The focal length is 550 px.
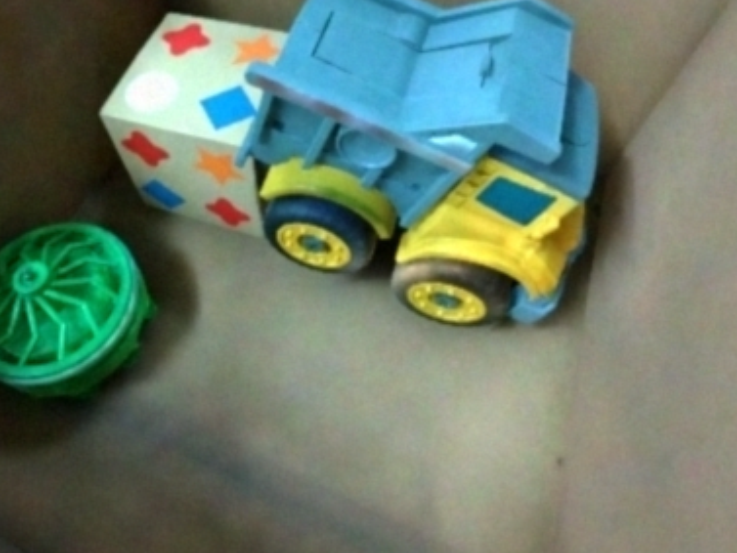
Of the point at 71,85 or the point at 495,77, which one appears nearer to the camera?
the point at 495,77

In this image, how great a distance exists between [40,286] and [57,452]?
0.05 m

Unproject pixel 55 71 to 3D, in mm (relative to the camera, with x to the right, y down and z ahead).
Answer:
(-100, -65, 156)

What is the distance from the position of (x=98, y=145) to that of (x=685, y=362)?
0.19m

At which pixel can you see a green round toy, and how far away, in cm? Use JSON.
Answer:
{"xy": [28, 340], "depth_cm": 14.3}

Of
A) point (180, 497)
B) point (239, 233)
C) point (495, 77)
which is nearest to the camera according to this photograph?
point (495, 77)

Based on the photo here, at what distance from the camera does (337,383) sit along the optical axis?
0.17 m

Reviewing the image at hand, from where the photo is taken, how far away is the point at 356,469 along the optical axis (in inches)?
6.26

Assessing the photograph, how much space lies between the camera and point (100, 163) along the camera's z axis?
19.3cm

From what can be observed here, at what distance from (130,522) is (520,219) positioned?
129 millimetres

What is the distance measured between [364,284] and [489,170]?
69 mm

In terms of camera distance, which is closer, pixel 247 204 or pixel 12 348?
pixel 12 348

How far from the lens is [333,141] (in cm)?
13.1

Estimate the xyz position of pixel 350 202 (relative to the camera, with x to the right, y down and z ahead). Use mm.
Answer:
(-5, -19, 138)

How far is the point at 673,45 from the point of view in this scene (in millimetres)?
159

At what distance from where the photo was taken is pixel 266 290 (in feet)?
0.59

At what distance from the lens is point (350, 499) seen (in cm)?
15.6

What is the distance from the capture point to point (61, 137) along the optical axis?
16.9cm
